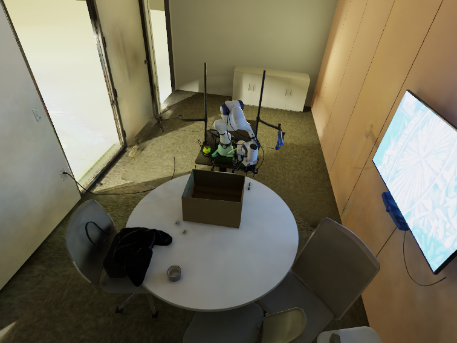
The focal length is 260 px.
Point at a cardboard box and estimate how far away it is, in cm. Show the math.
Pixel: (217, 195)
Edge pixels: (182, 194), (243, 202)
Span in pixels = √((243 − 182)² + (202 − 194)²) = 62 px
Physical span ≈ 50.6 cm
Depth = focal length × physical span ÷ span in pixels = 260 × 50.6 ÷ 62 = 212.2 cm
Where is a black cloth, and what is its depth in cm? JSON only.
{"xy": [140, 245], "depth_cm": 176.4}
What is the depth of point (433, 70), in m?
1.87
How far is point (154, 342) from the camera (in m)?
2.02
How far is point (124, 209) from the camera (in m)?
3.07
